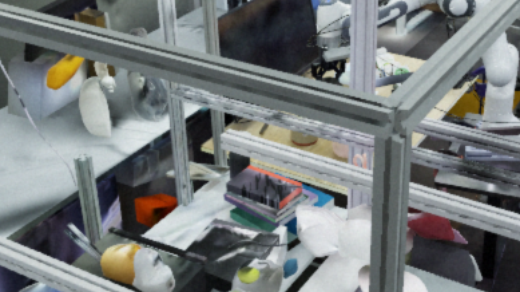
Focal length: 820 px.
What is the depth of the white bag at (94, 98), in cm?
322.1
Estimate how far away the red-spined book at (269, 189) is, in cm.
302.4
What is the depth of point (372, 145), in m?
2.480
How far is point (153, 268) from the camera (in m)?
2.128
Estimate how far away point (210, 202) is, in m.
3.041
